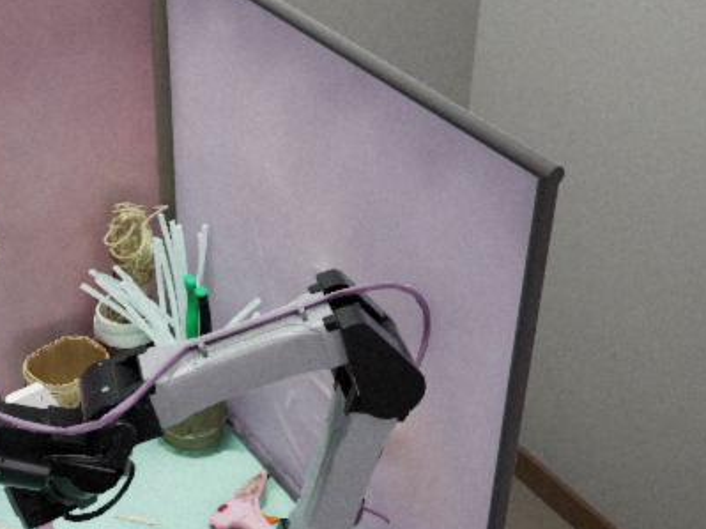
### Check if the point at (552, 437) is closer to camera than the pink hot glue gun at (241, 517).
No

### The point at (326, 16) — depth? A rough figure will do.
About 2.2 m

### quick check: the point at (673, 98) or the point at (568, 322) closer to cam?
The point at (673, 98)

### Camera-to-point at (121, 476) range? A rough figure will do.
About 1.1 m

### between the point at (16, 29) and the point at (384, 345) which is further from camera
The point at (16, 29)

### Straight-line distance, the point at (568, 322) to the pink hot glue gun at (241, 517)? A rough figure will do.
About 1.1 m

